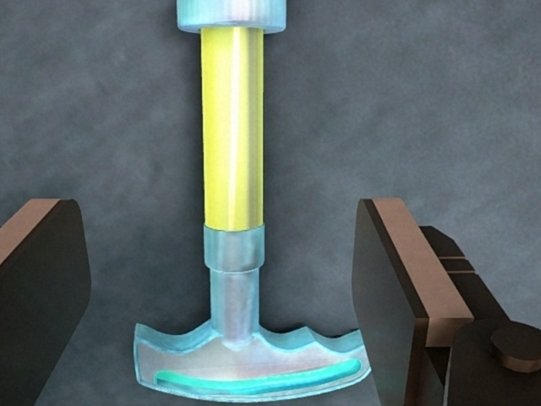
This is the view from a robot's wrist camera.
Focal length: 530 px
Operator: The spot at pixel x=434, y=217 or the spot at pixel x=261, y=41, farther from camera?
A. the spot at pixel x=261, y=41 B. the spot at pixel x=434, y=217
Robot: B.
Operator: Need depth of the spot at pixel x=538, y=74 from the camera.
A. 17.2 centimetres B. 51.9 centimetres C. 89.9 centimetres D. 29.9 centimetres
Robot: A.
Operator: is the spot at pixel x=319, y=401 closer than 13 centimetres to the camera
A. Yes B. No
Robot: B.
